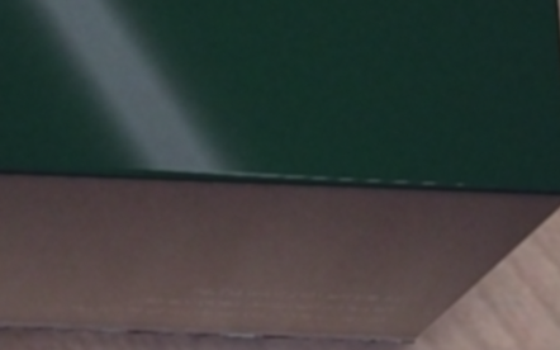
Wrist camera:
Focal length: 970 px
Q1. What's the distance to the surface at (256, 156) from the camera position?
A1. 9.0cm

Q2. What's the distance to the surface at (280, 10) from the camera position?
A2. 9.5cm

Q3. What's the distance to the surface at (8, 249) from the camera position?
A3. 11.2cm

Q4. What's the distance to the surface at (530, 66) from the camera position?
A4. 9.5cm

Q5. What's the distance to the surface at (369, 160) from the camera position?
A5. 9.0cm

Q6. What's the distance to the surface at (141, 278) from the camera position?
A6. 12.4cm

